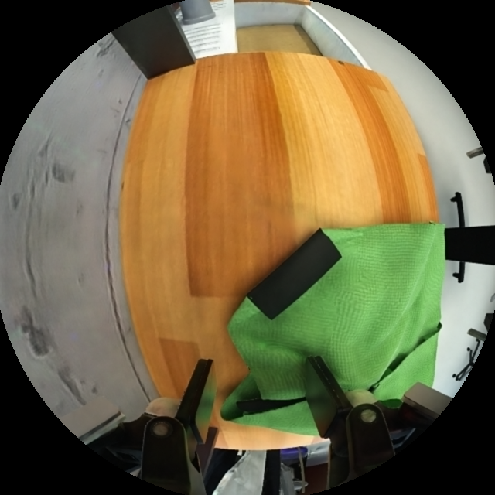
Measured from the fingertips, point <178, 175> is 4.5 in away.
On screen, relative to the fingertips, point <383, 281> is higher.
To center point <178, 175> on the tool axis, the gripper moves 1.9 in to the left and 4.1 in up.
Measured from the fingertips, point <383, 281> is 3.2 in away.
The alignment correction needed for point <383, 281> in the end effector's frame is 2.7 in to the right and 1.6 in up.
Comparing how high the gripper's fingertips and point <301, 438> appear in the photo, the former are higher.
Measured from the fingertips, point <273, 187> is 3.7 in away.
